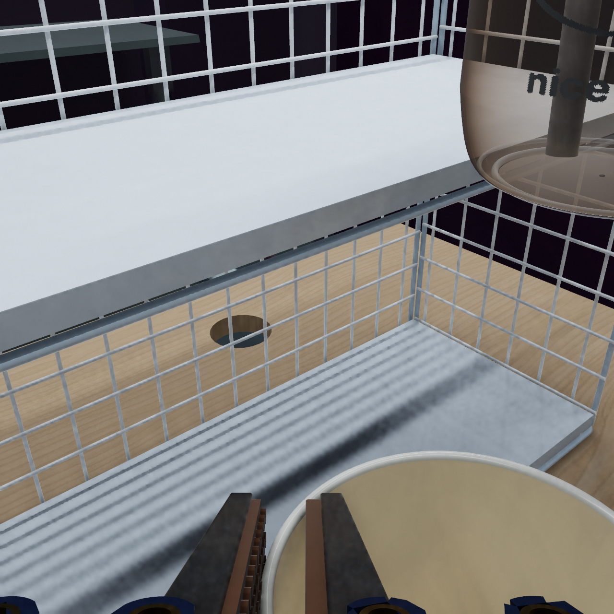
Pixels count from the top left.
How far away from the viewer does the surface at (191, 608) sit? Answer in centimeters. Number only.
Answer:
7.7
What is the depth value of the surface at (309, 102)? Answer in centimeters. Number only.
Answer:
29.9
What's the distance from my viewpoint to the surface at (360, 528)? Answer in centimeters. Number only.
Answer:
15.7
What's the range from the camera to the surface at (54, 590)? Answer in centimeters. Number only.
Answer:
30.0
